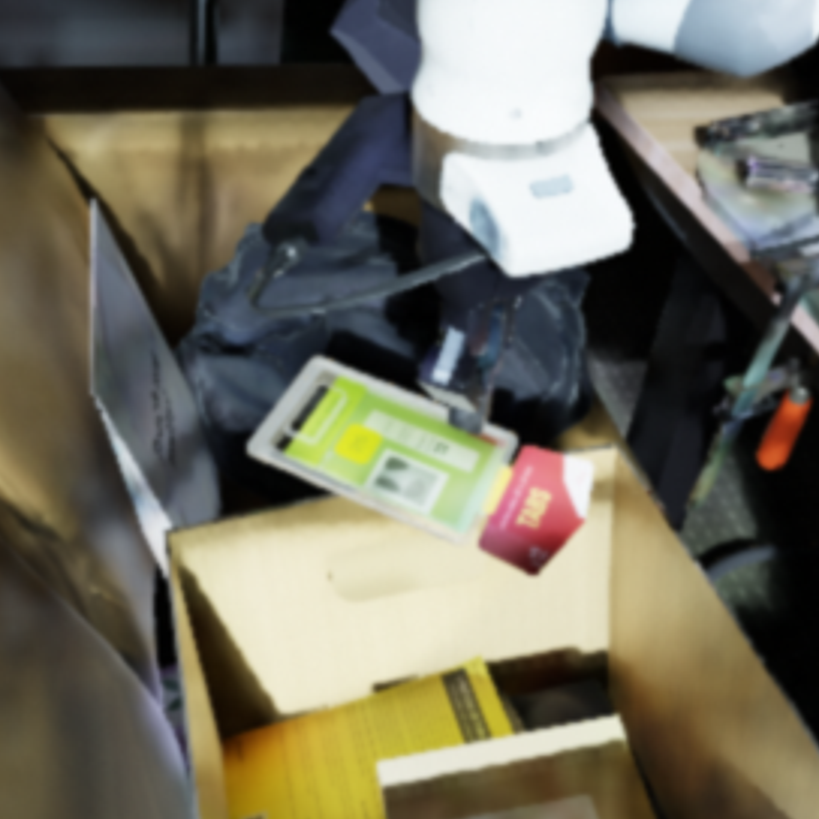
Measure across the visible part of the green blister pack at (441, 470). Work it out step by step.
True size ≈ 19.3 cm
Edge pixels: (277, 405), (580, 526)
Size in pixels = √((580 − 277)² + (526 − 405)²) = 326 px
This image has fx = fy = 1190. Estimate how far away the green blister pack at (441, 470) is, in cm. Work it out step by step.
Distance from the camera = focal length × true size / size in pixels = 1190 × 19.3 / 326 = 70.5 cm
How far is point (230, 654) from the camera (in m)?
0.849
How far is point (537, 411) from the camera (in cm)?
105.3
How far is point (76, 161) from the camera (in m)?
1.209
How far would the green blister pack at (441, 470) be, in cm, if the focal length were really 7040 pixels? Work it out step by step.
Distance from the camera = focal length × true size / size in pixels = 7040 × 19.3 / 326 = 416.8 cm
